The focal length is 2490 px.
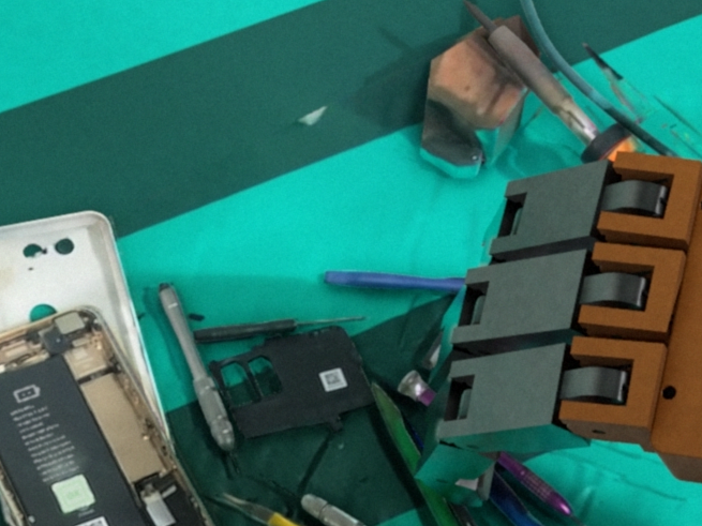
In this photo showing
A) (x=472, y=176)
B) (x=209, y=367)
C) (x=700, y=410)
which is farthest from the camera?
(x=472, y=176)

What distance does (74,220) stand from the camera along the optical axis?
113.1 centimetres

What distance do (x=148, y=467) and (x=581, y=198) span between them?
0.232m

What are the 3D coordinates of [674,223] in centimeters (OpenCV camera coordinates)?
(11.7, -1.4, 90.4)

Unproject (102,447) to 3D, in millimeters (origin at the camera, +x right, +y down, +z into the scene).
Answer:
(-105, 78, 1050)

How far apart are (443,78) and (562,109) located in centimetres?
5.7

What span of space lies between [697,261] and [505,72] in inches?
11.02

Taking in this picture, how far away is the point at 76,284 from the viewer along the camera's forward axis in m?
1.112

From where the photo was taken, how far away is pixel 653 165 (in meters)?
0.915

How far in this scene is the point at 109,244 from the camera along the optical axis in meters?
1.124

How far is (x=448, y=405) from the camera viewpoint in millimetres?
962

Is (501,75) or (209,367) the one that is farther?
(501,75)

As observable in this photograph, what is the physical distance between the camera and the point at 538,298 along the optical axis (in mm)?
932

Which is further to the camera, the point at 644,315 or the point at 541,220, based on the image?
the point at 541,220

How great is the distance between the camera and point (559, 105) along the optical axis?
1.149m

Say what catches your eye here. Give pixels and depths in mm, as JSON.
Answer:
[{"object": "opened phone", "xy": [134, 520], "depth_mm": 1030}, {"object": "purple screwdriver", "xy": [541, 486], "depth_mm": 1056}, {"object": "black phone frame bracket", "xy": [338, 378], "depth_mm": 1089}]

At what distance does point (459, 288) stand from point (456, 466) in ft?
0.482

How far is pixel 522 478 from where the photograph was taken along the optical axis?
106.0cm
